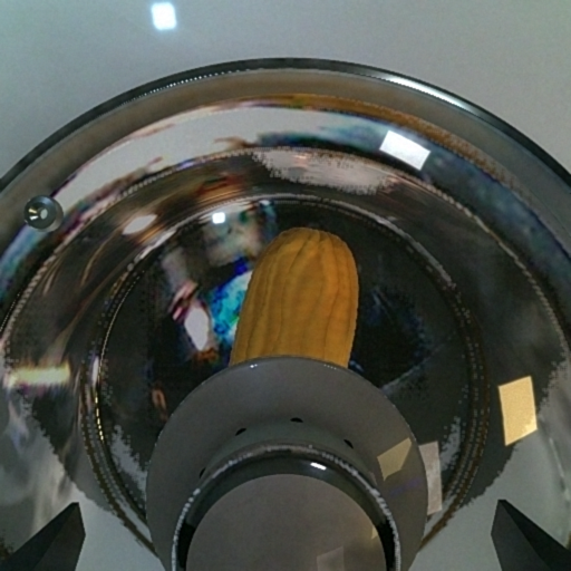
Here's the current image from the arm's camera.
How far away along the pointing direction is the spot at pixel <260, 7> from the gripper fingertips? Use inches.
Approx. 10.1 in.
The spot at pixel <260, 7> relative to the end effector axis, up/down, as seen from the wrist camera? Use inches.
5.5 in up.
Is the spot at pixel <524, 80> less than 25 in away from the gripper tips or not? (Y/N)
Y.
how far is the spot at pixel <397, 31> off the gripper centerline, left or right? Use inches.
2.7 in to the right.
